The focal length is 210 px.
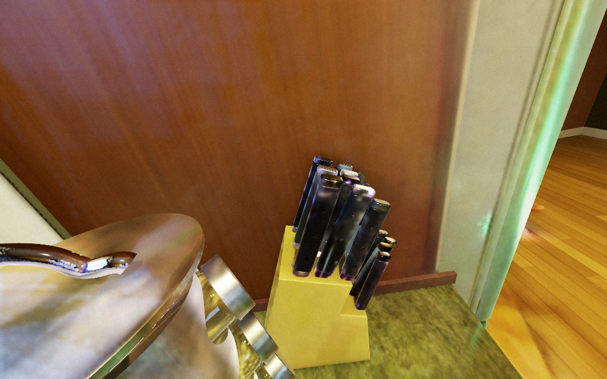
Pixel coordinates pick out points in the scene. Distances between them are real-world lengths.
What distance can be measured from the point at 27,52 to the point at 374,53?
1.259 ft

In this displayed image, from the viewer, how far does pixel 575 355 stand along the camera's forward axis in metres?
0.948

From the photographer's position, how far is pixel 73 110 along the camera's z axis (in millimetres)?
257

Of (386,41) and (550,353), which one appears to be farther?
(550,353)

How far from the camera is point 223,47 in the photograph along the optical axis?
23.1cm

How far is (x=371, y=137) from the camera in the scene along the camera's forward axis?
0.282 m

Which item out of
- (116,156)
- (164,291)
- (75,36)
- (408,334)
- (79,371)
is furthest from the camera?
(408,334)

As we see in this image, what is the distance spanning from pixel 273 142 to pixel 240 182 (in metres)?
0.080

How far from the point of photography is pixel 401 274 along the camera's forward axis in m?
0.409

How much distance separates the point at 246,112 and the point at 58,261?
0.215m

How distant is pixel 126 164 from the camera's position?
291mm

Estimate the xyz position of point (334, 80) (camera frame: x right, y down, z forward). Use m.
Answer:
(0.036, -0.130, 0.249)

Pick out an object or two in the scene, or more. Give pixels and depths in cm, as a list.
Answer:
- knife (381, 206): 19.8 cm

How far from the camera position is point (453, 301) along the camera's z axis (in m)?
0.383

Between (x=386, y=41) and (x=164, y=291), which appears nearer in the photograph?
(x=164, y=291)

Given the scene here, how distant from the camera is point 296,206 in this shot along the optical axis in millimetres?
330

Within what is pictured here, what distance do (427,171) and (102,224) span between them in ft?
1.685

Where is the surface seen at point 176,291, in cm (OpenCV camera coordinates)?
(-6.0, 4.9, 9.9)
